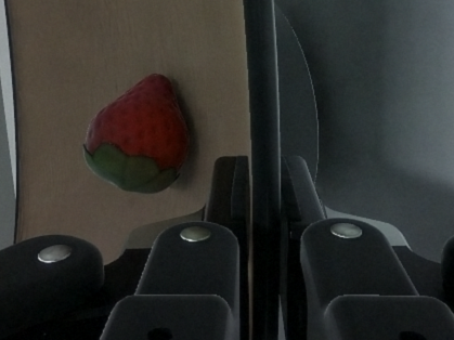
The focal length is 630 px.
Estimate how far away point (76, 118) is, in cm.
26.2
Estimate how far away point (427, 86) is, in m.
0.147
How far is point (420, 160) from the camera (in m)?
0.153
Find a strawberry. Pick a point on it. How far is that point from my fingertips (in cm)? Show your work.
Where the fingertips would meet: pixel (259, 202), depth ~ 13.4 cm
Strawberry: pixel (135, 152), depth ~ 18.7 cm
Forward = object depth - fingertip depth = 18.7 - 13.4 = 5.3 cm
Right of the fingertips ~ -3.5 cm
Down from the fingertips ~ -0.5 cm
Distance = sqrt(forward**2 + right**2 + down**2) = sqrt(5.3**2 + (-3.5)**2 + (-0.5)**2) = 6.4 cm
